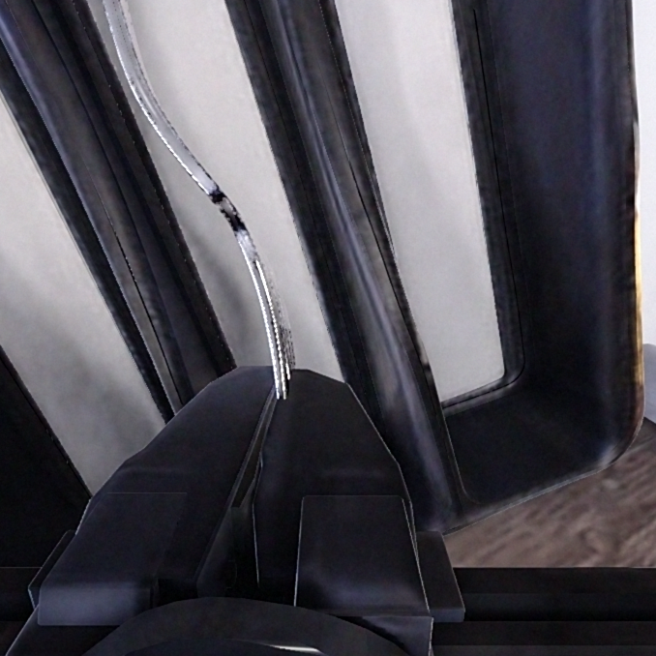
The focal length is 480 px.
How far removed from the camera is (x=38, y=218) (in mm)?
126

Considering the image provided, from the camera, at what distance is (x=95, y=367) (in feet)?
0.465

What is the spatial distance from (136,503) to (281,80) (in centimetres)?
11.5

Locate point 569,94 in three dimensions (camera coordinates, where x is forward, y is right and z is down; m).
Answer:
(0.122, 0.059, -0.057)

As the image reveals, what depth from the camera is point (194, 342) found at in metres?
0.136

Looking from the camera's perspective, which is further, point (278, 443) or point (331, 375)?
point (331, 375)

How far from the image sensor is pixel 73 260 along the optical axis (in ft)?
0.431

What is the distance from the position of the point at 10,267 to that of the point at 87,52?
0.058 meters

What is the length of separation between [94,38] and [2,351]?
0.281 ft

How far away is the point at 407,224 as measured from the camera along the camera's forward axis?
15.0 cm

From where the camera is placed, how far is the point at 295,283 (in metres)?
0.147

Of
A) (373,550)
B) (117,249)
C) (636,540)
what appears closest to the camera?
(373,550)

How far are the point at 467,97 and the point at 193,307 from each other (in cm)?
10.0

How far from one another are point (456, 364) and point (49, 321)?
12.8cm

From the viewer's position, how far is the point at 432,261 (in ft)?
0.510

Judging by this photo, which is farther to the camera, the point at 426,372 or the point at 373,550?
the point at 426,372

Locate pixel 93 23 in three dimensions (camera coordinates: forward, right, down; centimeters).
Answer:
(11.8, -5.6, -7.2)

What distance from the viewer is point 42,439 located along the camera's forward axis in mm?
145

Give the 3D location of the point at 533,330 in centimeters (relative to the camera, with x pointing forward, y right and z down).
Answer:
(17.0, 7.2, 0.1)

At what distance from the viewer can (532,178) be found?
0.473 ft

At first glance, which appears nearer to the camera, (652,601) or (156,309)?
(652,601)

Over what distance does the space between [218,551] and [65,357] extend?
114mm

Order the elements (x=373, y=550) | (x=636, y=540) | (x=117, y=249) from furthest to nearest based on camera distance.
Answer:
(x=636, y=540) → (x=117, y=249) → (x=373, y=550)
